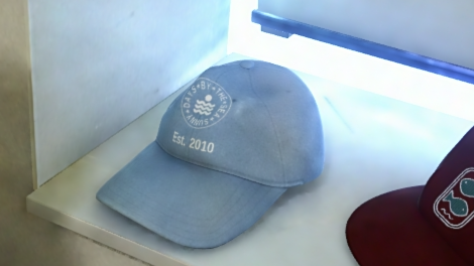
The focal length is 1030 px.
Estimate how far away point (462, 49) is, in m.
1.132
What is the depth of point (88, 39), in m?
1.015
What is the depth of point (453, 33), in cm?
113.2
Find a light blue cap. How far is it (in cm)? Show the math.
Position in the image: (230, 167)
Endpoints: (168, 107), (268, 208)
Apparent size = sqrt((268 - 168)^2 + (208 - 107)^2) = 142 px
True size ≈ 13.9 cm
Distance from the camera = focal length * true size / apparent size = 1030 * 13.9 / 142 = 100.8 cm
